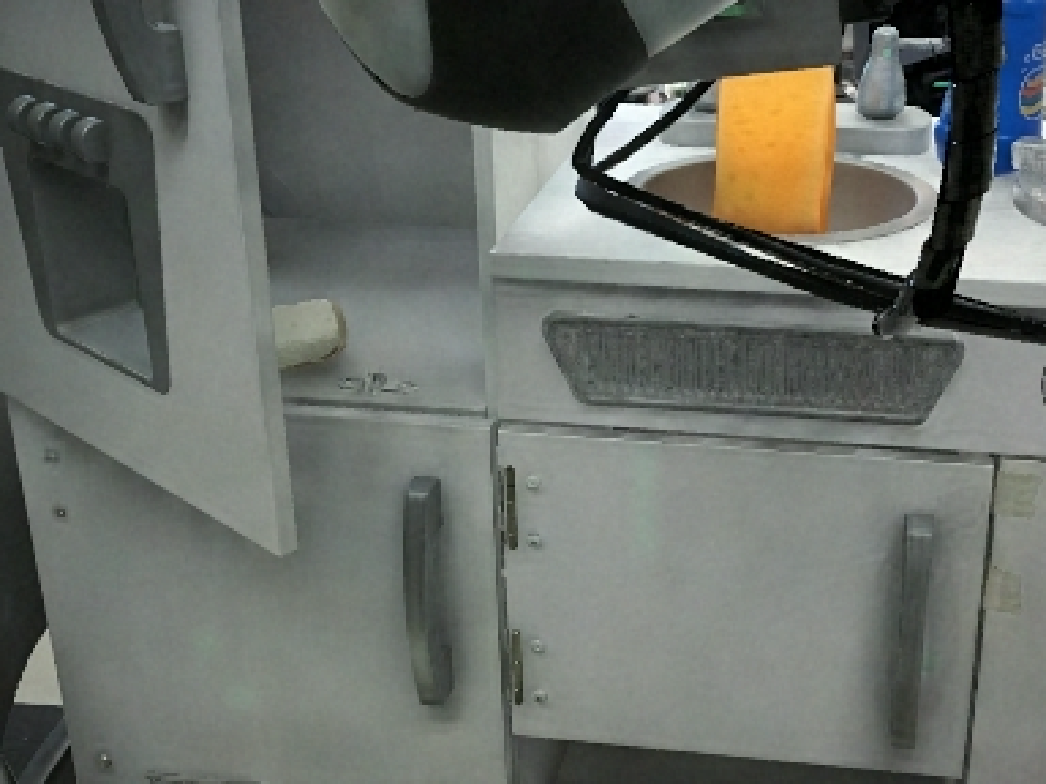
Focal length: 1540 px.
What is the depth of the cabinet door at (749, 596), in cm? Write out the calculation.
Physical size ≈ 23.7 cm
Endpoints: (504, 573), (977, 618)
Apparent size = √((977 − 504)² + (618 − 573)²) = 475 px
Distance from the camera = focal length × physical size / apparent size = 1540 × 23.7 / 475 = 76.8 cm
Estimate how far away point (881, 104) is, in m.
0.87
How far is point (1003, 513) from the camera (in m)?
0.73
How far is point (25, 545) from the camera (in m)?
0.96
